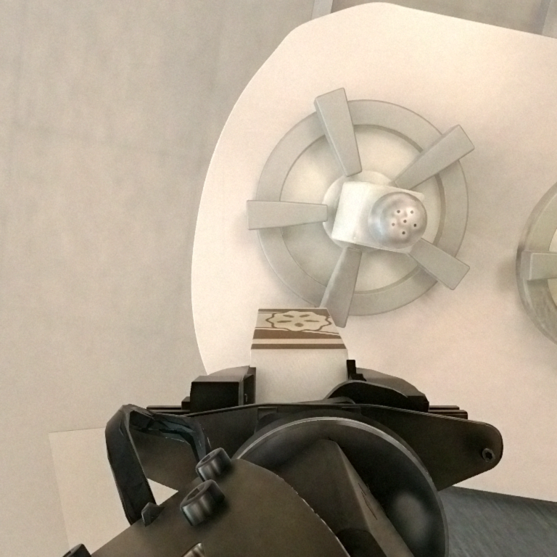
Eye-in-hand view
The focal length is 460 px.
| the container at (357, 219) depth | 21.9cm. |
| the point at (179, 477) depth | 12.0cm. |
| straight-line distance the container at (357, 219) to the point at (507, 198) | 12.8cm. |
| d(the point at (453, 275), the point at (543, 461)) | 15.7cm. |
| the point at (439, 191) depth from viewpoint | 28.4cm. |
